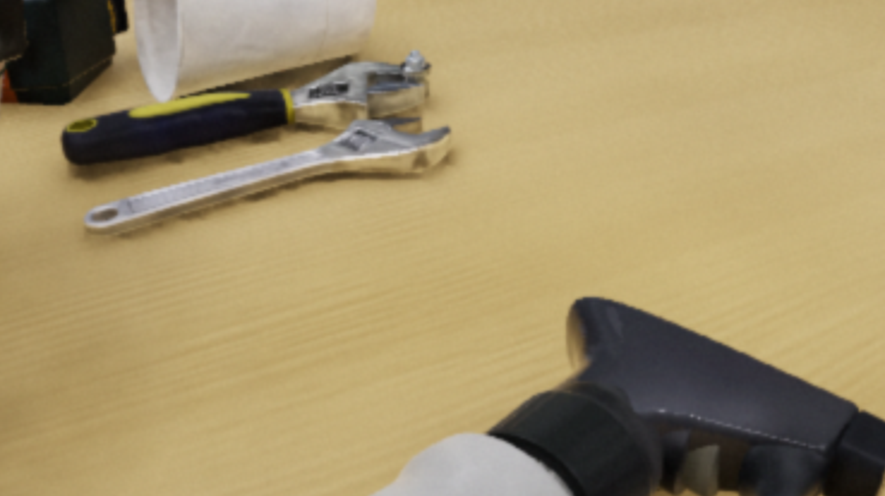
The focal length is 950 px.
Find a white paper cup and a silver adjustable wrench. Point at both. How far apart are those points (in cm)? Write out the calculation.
White paper cup: pixel (183, 25), depth ≈ 40.7 cm
Silver adjustable wrench: pixel (372, 154), depth ≈ 36.6 cm
Offset across the image ≈ 11.2 cm
Depth offset = 40.7 − 36.6 = 4.1 cm
Distance = √(offset across the image² + depth offset²) = √(11.2² + 4.1²) = 11.9 cm
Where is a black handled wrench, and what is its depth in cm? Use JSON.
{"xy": [229, 113], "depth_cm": 39.5}
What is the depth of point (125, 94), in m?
0.464
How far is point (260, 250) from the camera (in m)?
0.323
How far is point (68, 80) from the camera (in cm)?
44.7
